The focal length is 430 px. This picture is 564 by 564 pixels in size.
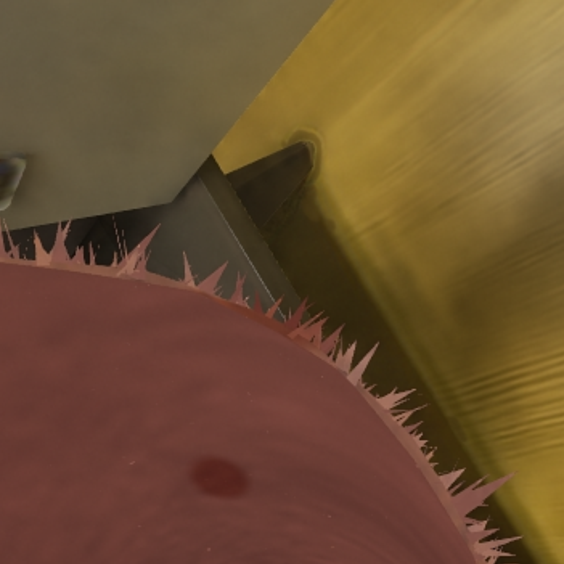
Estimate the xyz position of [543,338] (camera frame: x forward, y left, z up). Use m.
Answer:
(0.235, -0.154, -0.033)

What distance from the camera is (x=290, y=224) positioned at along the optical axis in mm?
322

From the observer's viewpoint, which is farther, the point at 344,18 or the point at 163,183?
the point at 344,18

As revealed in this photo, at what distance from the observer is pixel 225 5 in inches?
4.09

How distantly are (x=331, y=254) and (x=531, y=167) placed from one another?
14.0cm

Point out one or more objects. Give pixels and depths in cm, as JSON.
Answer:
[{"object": "pink fuzzy toy", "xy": [47, 534], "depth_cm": 5.2}]

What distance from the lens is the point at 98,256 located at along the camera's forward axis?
24.6cm

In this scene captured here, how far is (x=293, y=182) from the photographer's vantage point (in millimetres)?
272

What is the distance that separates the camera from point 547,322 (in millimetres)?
232

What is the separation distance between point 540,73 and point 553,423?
0.659 ft

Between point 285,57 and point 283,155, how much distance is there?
131 millimetres

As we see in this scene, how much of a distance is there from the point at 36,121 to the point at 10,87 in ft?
0.04

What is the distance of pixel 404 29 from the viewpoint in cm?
23.4

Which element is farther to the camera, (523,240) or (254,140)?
(254,140)

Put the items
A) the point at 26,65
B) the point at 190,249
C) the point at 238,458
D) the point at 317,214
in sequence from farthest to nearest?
the point at 317,214 > the point at 190,249 > the point at 26,65 > the point at 238,458

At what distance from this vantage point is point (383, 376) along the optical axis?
312 millimetres

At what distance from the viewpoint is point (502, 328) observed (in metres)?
0.25

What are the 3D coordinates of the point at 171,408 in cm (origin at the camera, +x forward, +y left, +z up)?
(4.5, 1.1, -1.3)
